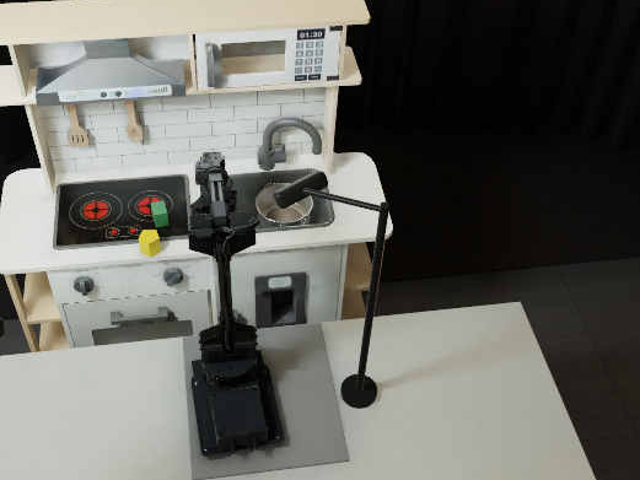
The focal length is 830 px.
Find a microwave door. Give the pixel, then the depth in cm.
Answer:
(226,55), 154.7 cm

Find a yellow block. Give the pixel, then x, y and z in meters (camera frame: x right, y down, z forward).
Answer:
(145, 241), at (-0.340, 0.002, 1.612)

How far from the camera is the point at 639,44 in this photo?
2.585 meters

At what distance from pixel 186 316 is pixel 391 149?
1.175 meters

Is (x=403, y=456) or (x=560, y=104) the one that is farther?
(x=560, y=104)

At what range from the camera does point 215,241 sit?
1312 millimetres

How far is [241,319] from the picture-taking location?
184.1cm

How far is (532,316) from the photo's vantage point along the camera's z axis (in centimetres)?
229.1

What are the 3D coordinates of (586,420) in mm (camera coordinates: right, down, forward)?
(661, 448, 2070)

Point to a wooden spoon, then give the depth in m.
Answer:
(134, 130), 1.720 m

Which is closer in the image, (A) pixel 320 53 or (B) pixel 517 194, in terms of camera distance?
(A) pixel 320 53

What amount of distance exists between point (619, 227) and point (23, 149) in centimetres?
186.7

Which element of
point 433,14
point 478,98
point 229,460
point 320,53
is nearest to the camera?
point 229,460

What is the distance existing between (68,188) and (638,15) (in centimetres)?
172.6

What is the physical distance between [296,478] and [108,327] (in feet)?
1.893

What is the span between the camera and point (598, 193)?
2.638 meters

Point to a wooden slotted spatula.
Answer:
[74,119]

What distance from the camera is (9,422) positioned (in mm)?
1508

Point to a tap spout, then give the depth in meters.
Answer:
[310,128], 1.733 meters

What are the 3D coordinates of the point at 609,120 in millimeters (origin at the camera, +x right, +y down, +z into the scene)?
(972, -400, 2806)

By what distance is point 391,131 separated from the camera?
9.206ft

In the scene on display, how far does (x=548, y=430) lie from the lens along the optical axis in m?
1.549
